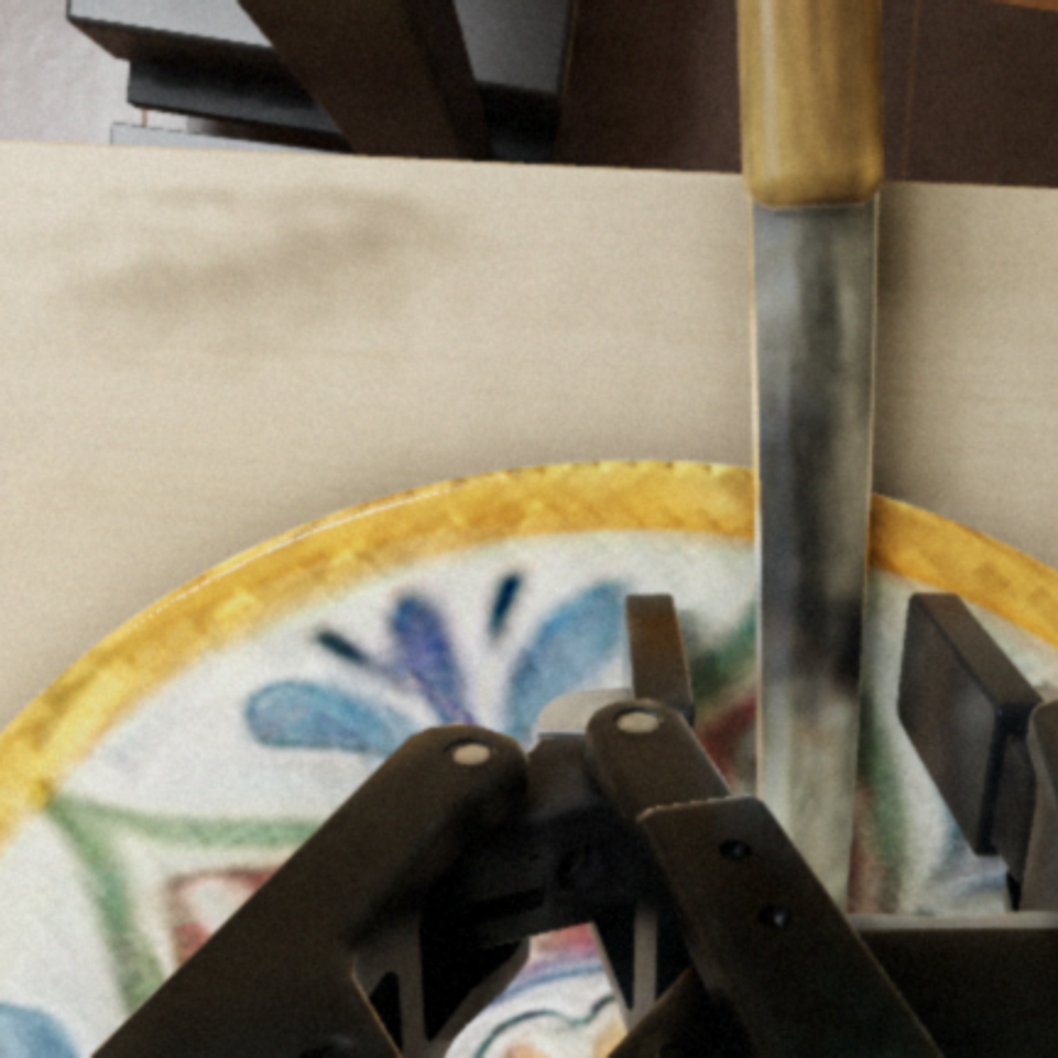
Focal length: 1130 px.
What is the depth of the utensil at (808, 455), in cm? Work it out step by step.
Real size ≈ 1.7 cm
Edge pixels: (754, 457), (871, 454)
Size in the image = √((871 − 754)² + (457 − 454)²) = 117 px
Depth = focal length × real size ÷ size in the image = 1130 × 1.7 ÷ 117 = 16.4 cm
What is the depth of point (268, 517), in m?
0.190
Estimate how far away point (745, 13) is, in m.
0.154
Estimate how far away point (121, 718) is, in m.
0.175
